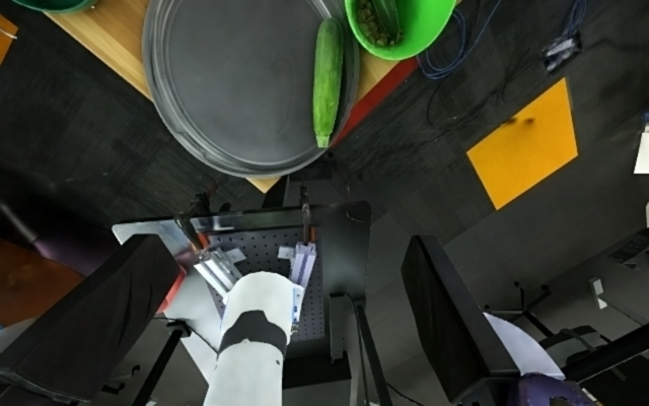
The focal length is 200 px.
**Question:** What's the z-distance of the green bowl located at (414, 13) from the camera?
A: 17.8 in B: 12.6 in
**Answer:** B

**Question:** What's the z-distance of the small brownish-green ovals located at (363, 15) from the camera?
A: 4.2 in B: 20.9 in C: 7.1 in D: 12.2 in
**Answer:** D

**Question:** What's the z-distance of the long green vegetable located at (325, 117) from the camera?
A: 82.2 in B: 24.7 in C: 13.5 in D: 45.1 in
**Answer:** C

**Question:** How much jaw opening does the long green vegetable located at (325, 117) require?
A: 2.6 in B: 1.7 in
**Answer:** B

